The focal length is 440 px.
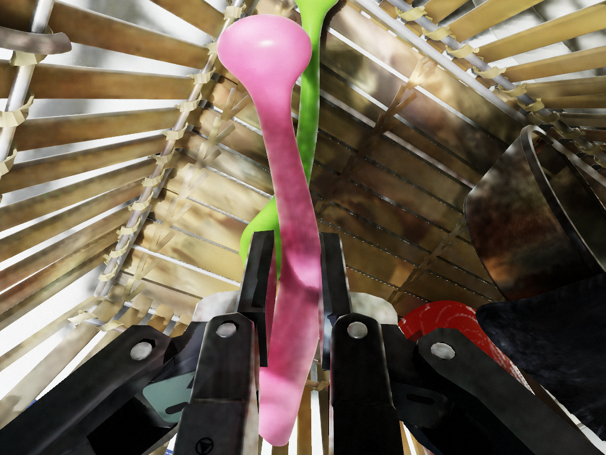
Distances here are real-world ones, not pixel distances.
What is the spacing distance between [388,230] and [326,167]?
5.2 cm

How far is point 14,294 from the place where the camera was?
159mm

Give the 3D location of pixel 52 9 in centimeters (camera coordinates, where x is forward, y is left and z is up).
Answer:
(9.5, 5.4, 4.7)

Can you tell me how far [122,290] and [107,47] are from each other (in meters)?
0.151

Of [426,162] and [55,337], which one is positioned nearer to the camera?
[426,162]

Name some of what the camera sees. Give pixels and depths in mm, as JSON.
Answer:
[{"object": "basket", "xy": [40, 19], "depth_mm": 91}, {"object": "pink utensil", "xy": [266, 48], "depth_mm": 93}]

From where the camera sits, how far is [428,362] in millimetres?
93

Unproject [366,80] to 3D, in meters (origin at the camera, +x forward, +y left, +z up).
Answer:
(0.187, -0.027, 0.063)

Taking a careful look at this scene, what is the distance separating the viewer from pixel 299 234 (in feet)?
0.407

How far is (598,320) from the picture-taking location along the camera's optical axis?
14.4 centimetres

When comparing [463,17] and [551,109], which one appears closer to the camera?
[463,17]

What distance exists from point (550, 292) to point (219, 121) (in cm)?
14.4

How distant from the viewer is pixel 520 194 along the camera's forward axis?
6.74 inches

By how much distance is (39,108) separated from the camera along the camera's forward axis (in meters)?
0.182

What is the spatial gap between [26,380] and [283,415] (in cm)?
11.0

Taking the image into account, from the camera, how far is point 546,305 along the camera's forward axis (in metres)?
0.149

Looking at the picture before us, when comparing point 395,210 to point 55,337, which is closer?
point 395,210

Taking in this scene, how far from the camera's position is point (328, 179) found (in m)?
0.212
